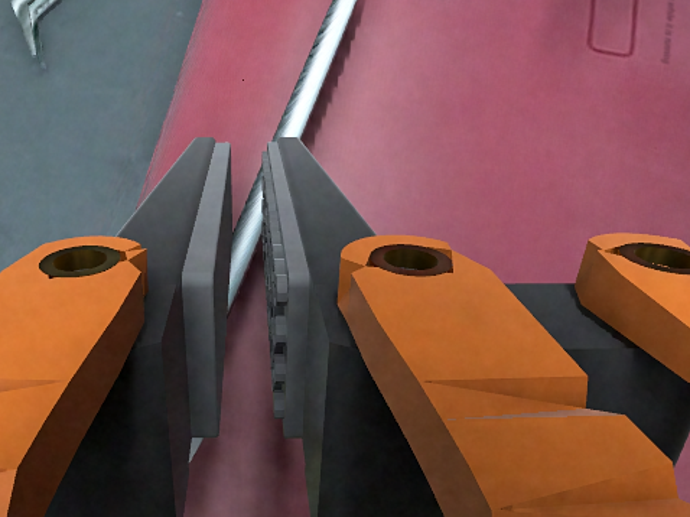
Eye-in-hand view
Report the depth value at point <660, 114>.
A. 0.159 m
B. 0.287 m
A. 0.159 m

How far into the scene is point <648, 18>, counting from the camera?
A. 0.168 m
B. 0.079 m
A. 0.168 m

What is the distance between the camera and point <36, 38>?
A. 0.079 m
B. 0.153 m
B. 0.153 m

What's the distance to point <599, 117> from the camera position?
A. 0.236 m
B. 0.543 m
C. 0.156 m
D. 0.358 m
C. 0.156 m

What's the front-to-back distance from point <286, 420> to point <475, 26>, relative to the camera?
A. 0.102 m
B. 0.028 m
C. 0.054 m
A. 0.102 m

